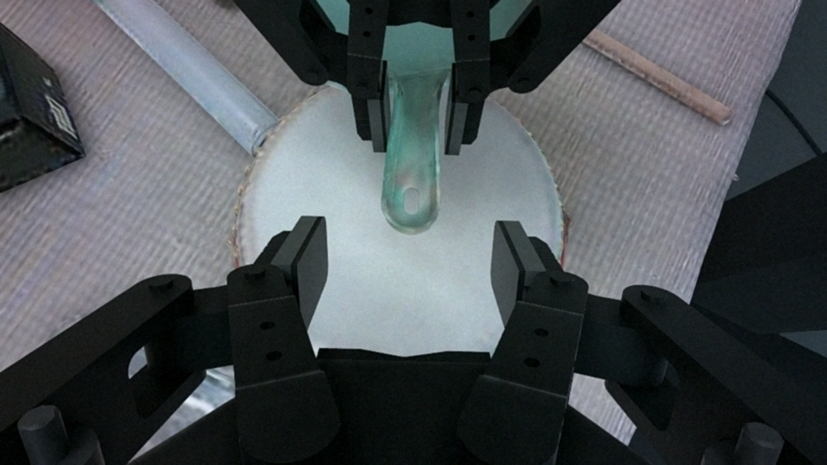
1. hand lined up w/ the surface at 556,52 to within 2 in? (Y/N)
N
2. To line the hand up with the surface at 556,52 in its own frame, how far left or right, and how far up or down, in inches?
Right: 2.0 in / up: 2.2 in
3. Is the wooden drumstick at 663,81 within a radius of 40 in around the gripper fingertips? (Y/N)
Y
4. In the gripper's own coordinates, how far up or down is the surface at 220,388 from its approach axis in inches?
Down: 8.4 in
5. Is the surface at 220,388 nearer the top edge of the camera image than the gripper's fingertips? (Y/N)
N
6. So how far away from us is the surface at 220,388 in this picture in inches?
16.4 in
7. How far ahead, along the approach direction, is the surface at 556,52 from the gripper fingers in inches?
1.8 in
